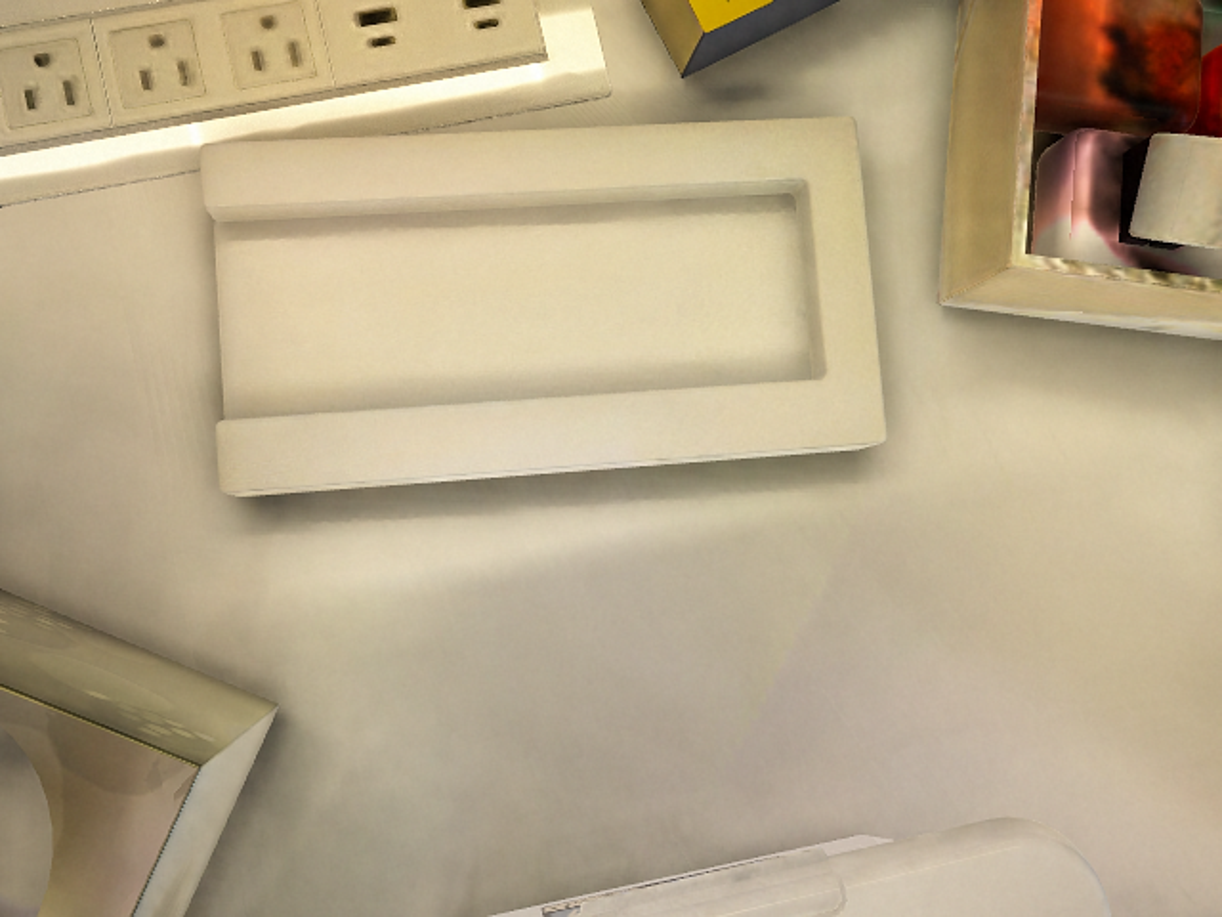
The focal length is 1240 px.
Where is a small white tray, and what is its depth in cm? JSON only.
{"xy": [407, 323], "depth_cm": 41.9}
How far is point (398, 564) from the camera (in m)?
0.423
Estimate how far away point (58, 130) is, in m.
0.419
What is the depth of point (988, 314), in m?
0.456
